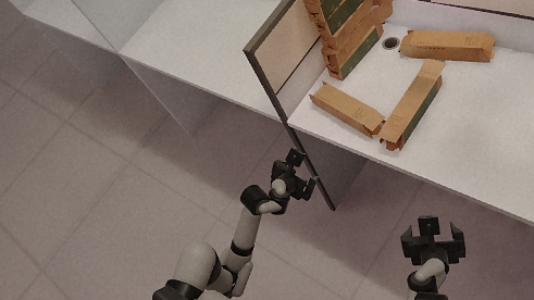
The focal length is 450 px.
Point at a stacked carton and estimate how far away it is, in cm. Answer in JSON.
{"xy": [356, 38], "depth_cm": 146.4}
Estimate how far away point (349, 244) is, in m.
2.005
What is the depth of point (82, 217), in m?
2.693
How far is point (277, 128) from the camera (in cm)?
248.2
